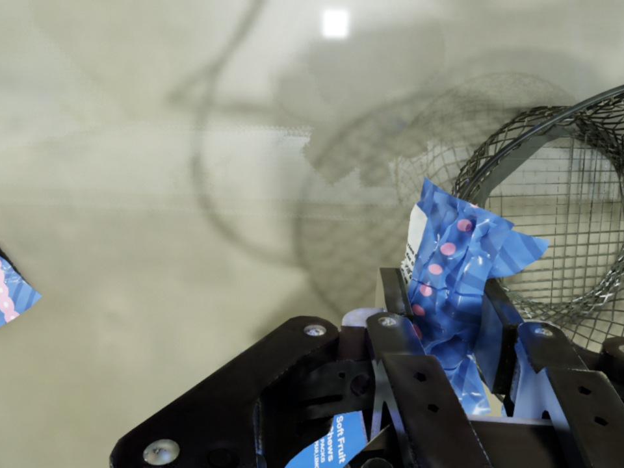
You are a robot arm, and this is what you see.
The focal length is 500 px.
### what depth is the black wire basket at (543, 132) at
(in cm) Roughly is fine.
21 centimeters

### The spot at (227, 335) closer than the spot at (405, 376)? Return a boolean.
false

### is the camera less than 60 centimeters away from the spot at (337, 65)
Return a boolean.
true

